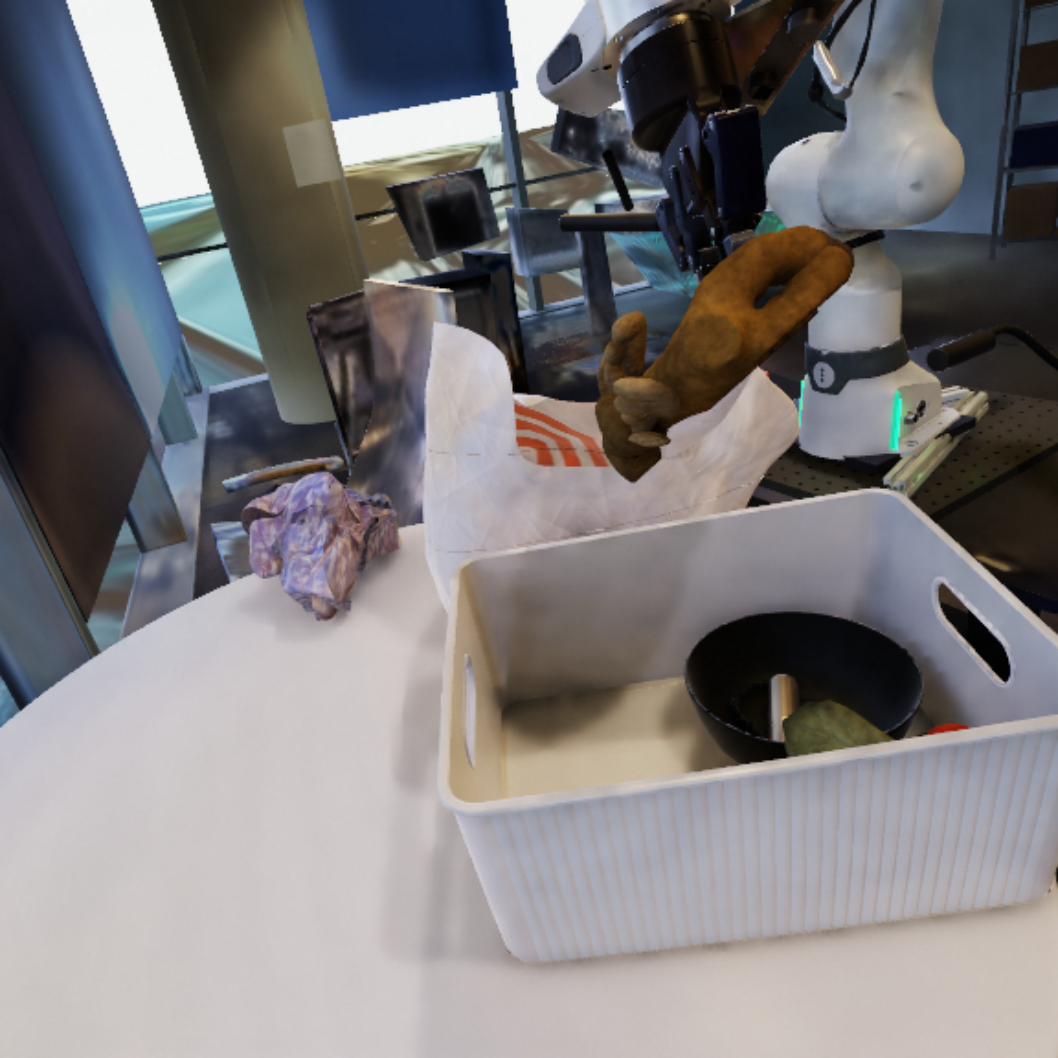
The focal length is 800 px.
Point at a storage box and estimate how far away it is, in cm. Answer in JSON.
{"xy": [592, 796], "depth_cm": 43.9}
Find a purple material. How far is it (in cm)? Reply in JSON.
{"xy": [333, 540], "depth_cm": 99.1}
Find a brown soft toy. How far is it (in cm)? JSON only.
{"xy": [640, 408], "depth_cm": 50.7}
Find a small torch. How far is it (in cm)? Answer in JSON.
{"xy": [788, 689], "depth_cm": 67.9}
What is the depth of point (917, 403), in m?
1.05
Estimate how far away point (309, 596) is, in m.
0.96
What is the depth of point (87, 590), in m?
1.78
